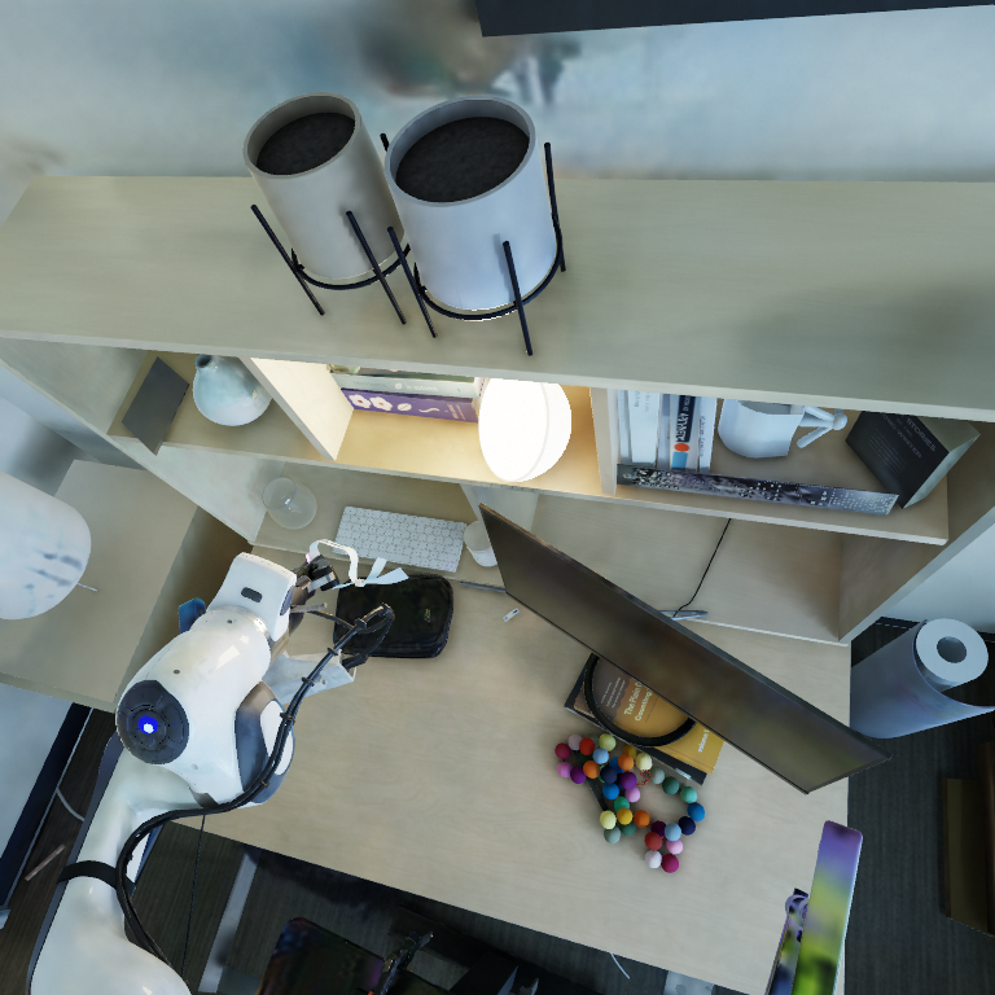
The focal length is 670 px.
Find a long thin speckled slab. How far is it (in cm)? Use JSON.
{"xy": [833, 500], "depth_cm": 78.4}
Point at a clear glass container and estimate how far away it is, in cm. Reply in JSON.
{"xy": [301, 505], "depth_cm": 138.8}
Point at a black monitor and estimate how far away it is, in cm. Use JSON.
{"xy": [812, 745], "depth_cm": 78.9}
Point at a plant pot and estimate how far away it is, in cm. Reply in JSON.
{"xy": [477, 245], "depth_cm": 51.9}
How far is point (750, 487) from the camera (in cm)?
80.1
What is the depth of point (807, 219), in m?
0.644
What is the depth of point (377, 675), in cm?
131.5
